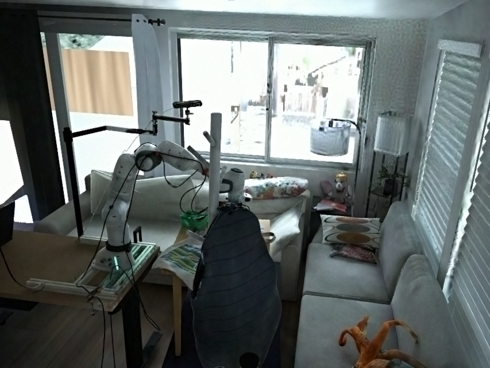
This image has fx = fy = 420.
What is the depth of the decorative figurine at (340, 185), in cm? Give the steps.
Physical size ~ 27.6 cm
Endpoints: (340, 173), (340, 202)
Size in pixels = 202 - 173 = 29 px
Distance from the camera = focal length * physical size / size in pixels = 420 * 27.6 / 29 = 399.7 cm
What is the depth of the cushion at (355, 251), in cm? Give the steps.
Physical size ~ 33.9 cm
Endpoints: (330, 248), (375, 255)
Size in pixels = sqrt((375 - 330)**2 + (255 - 248)**2) = 46 px
Distance from the camera = focal length * physical size / size in pixels = 420 * 33.9 / 46 = 309.5 cm
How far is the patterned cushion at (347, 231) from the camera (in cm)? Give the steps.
Physical size ~ 44.8 cm
Endpoints: (322, 230), (380, 233)
Size in pixels = sqrt((380 - 322)**2 + (233 - 230)**2) = 58 px
Distance from the camera = focal length * physical size / size in pixels = 420 * 44.8 / 58 = 324.4 cm
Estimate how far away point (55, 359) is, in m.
2.674
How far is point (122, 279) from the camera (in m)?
2.183
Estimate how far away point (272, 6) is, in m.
3.054
